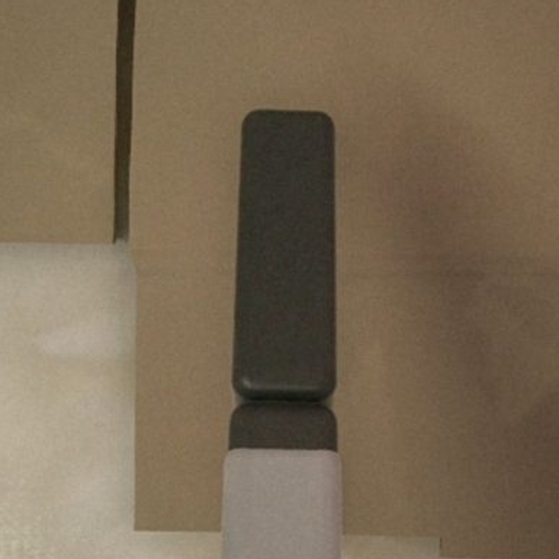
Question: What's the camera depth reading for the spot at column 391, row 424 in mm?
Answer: 168 mm

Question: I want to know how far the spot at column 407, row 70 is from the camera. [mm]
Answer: 168 mm

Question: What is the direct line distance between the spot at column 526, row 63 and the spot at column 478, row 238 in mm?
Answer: 32 mm

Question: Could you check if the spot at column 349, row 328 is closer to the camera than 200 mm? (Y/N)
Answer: Y

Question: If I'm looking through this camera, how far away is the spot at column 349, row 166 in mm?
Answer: 167 mm

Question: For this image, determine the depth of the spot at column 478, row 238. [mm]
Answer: 166 mm

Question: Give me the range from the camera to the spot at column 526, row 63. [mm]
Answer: 167 mm

